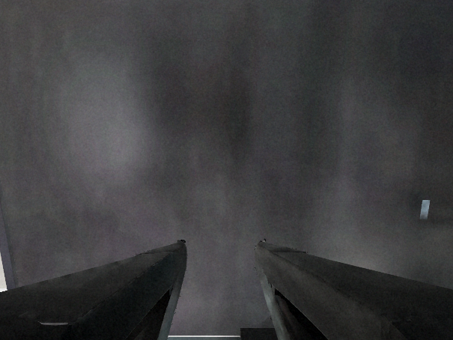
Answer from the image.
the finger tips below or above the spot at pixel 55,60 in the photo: Below
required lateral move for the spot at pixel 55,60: Left
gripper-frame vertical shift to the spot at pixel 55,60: Up 0.11 m
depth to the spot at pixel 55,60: 0.19 m
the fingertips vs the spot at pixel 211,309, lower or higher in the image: Higher
